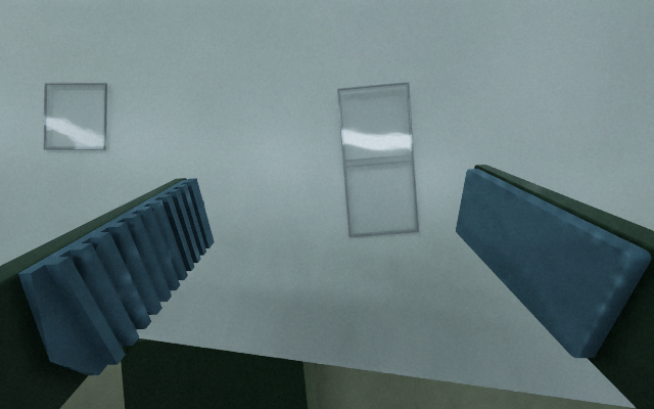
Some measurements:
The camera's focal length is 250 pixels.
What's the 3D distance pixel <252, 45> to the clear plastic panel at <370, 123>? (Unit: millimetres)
107 mm
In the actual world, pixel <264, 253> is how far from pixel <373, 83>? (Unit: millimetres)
150 mm
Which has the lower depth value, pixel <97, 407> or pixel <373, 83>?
pixel <373, 83>
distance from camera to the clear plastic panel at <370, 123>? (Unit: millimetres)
175 mm
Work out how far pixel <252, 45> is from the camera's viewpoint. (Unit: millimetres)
185 mm
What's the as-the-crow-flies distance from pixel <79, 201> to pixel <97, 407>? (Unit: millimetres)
1288 mm
